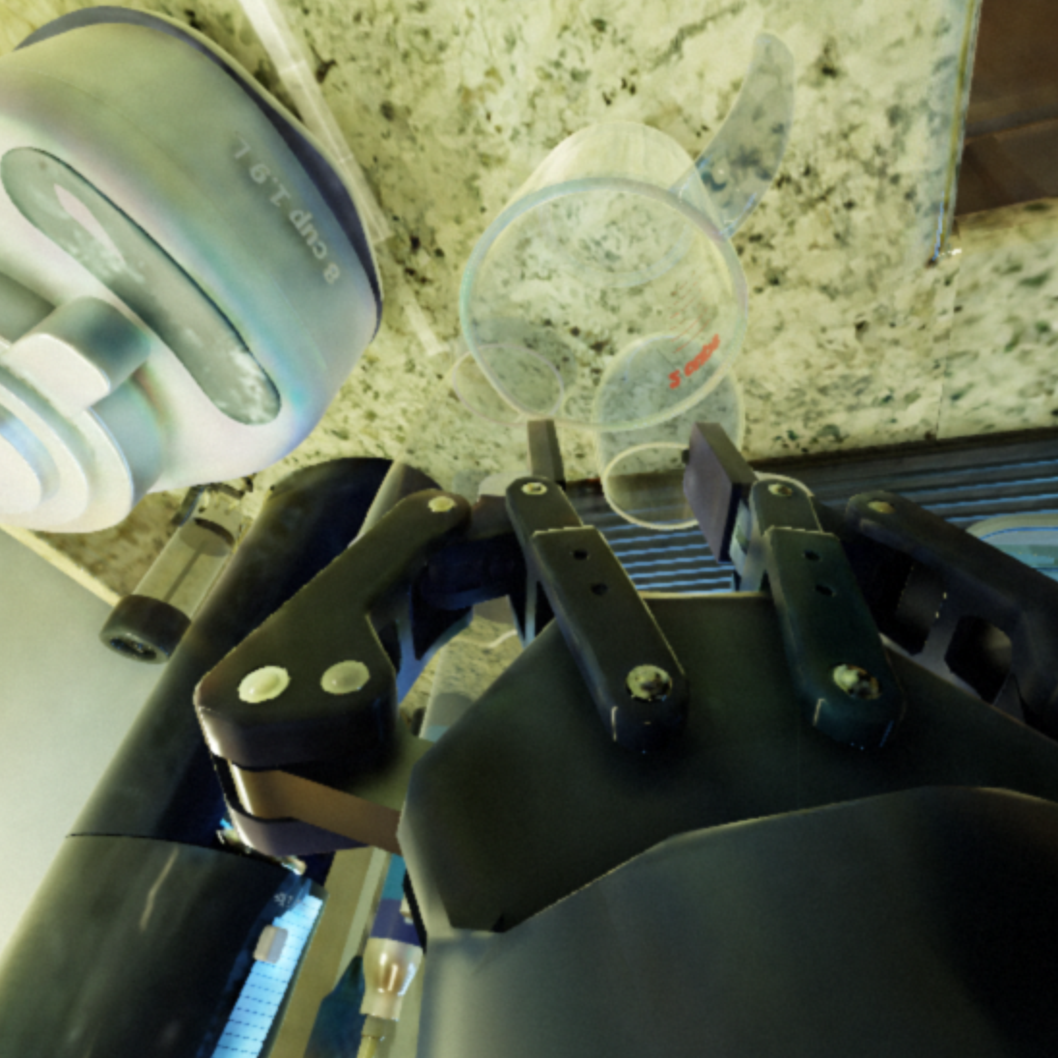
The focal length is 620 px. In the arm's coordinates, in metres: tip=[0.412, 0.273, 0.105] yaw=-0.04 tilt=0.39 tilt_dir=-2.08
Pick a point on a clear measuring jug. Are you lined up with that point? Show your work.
Clear measuring jug: pixel (585, 340)
Spot straight below the gripper: (648, 171)
Error right in the picture ≈ -0.020 m
Error up in the picture ≈ -0.070 m
Picture right, in the arm's axes = (cos(yaw), sin(yaw)) = (cos(-0.04), sin(-0.04)) = (0.999, -0.040)
Picture up, in the arm's axes = (-sin(yaw), cos(yaw)) = (0.040, 0.999)
Move = error right · picture right + error up · picture up = -0.020 · (0.999, -0.040) + (-0.070) · (0.040, 0.999) = (-0.023, -0.069) m
New position = tip + move = (0.412, 0.273) + (-0.023, -0.069) = (0.389, 0.204) m
Distance to move = √((-0.023)² + (-0.069)²) = 0.073 m
Lined up (within 0.02 m)? 0.073 ≥ 0.02, so no
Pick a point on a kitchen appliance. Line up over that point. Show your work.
Kitchen appliance: pixel (31, 224)
Spot straight below the gripper: (648, 171)
Error right in the picture ≈ -0.236 m
Error up in the picture ≈ 0.001 m
Picture right, in the arm's axes = (cos(yaw), sin(yaw)) = (cos(-0.04), sin(-0.04)) = (0.999, -0.040)
Picture up, in the arm's axes = (-sin(yaw), cos(yaw)) = (0.040, 0.999)
Move = error right · picture right + error up · picture up = -0.236 · (0.999, -0.040) + 0.001 · (0.040, 0.999) = (-0.236, 0.010) m
New position = tip + move = (0.412, 0.273) + (-0.236, 0.010) = (0.176, 0.283) m
Distance to move = √((-0.236)² + 0.010²) = 0.236 m
Lined up before moving (within 0.02 m)? 0.236 ≥ 0.02, so no
